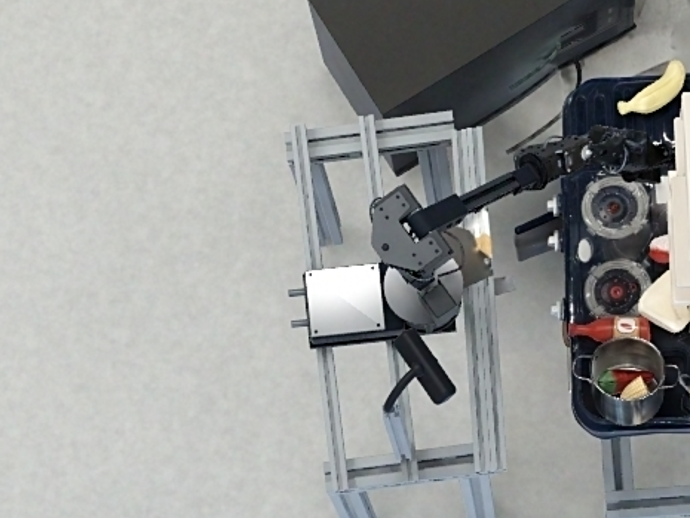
range to the silver metal pot at (640, 351) (feet) = 13.8
3D dist the yellow banana at (672, 76) to the silver metal pot at (640, 351) (feet) = 1.2
viewer distance to the red ketchup bottle at (598, 333) (feet) = 13.7
the yellow banana at (672, 76) distance from lens (feet) = 14.0
the spot at (423, 166) depth from viewpoint (feet) = 14.5
